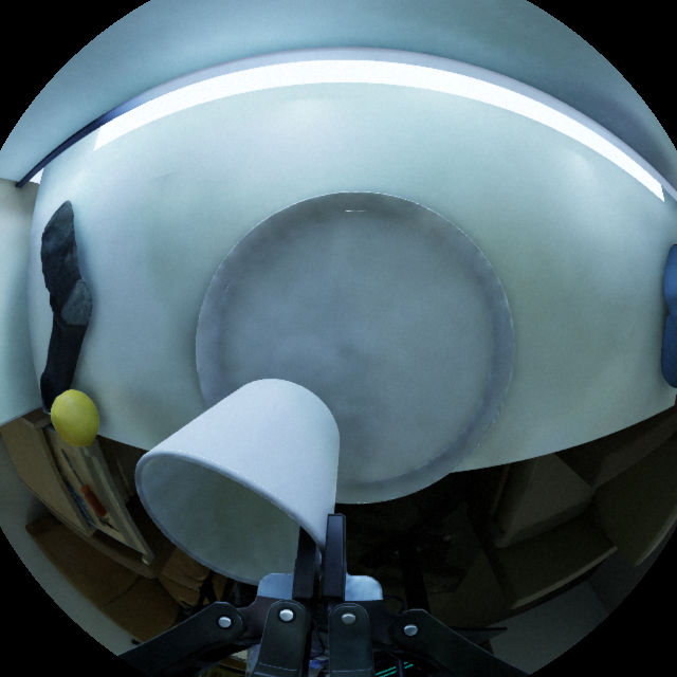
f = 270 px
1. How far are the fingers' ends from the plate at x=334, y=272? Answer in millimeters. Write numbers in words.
one hundred sixty-five millimetres
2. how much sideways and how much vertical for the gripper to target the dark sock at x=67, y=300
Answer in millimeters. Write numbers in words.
three hundred millimetres to the left; eighty-two millimetres up
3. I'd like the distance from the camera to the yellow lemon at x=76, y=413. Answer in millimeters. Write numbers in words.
one hundred ninety-one millimetres
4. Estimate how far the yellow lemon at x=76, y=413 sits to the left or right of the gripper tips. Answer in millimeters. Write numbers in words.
two hundred ninety-three millimetres to the left
